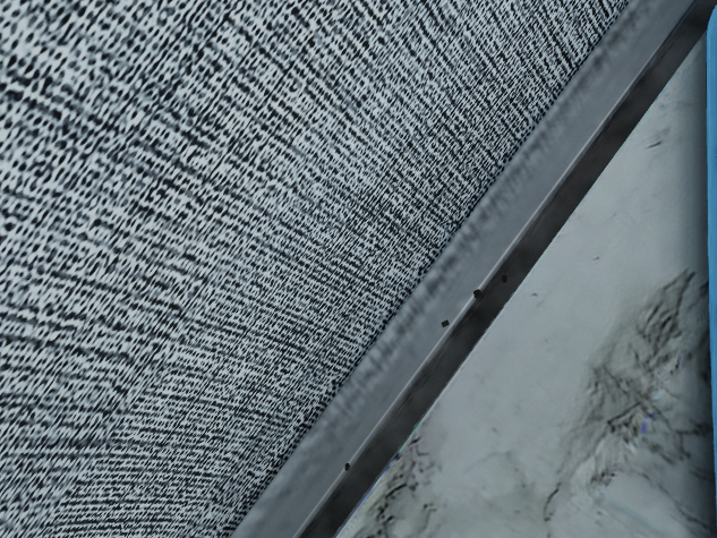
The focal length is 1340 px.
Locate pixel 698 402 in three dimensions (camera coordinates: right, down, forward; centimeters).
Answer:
(15.9, 6.3, 62.1)

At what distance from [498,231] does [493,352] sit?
6.3 cm

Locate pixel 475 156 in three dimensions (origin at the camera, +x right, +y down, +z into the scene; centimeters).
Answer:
(5.7, -5.5, 65.1)

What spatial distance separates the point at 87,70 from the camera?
35.2 centimetres

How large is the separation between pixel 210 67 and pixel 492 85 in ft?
0.779

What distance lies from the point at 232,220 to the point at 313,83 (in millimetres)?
59

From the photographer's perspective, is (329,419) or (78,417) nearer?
(78,417)

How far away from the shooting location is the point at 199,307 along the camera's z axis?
0.519 meters

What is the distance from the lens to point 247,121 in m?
0.452

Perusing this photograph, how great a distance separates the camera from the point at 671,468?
620mm

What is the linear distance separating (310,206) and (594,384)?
17.8 centimetres

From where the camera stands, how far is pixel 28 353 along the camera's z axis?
0.427 m

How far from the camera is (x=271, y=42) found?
0.430 metres

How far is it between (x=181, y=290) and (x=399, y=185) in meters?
0.144

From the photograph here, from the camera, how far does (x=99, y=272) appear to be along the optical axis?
432 mm

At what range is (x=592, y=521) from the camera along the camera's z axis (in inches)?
24.66

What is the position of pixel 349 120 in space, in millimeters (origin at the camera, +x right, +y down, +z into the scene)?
(-4, -58, 523)

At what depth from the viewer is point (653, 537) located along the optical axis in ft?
2.028

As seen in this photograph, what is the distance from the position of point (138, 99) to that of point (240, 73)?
2.00 inches
